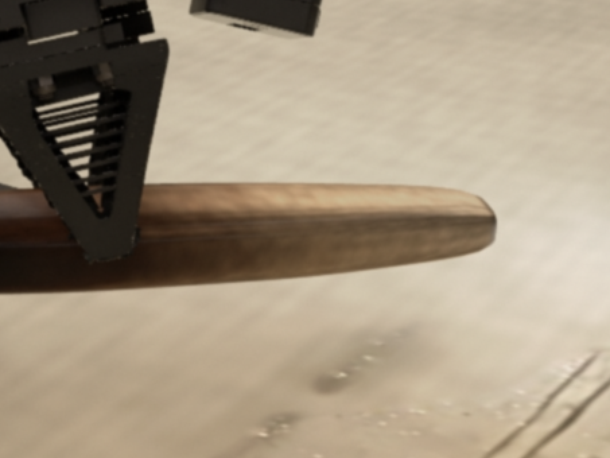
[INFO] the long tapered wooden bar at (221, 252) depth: 0.65 m
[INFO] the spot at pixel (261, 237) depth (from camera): 0.65 m
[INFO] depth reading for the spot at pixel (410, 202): 0.68 m
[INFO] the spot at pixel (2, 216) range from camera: 0.64 m
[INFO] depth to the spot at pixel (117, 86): 0.61 m
